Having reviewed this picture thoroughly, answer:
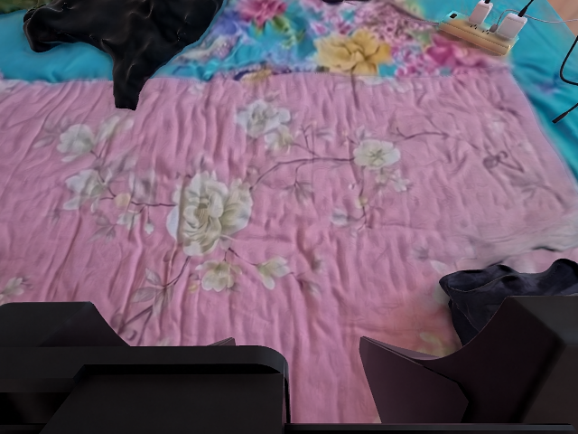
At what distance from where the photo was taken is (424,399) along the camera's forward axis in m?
0.08

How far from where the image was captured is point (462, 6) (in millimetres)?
726

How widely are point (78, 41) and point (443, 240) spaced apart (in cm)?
99.2

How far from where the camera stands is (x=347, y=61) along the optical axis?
2.066ft

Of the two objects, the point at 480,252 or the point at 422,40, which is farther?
the point at 422,40

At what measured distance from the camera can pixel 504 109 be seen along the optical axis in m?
0.54

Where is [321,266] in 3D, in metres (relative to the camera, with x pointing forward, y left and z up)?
(0.398, -0.052, -0.078)

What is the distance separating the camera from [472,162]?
0.49 meters

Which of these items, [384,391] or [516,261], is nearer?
[384,391]

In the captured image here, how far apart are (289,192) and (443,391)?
41.1 centimetres

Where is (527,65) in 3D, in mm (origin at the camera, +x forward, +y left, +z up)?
(608, -576, 365)

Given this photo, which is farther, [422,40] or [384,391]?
[422,40]

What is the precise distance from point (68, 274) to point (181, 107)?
1.251 ft

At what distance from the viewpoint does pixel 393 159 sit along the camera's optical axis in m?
0.49

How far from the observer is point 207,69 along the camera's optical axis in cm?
62.9

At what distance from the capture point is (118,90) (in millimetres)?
579

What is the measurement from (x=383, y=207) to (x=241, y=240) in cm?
25.5
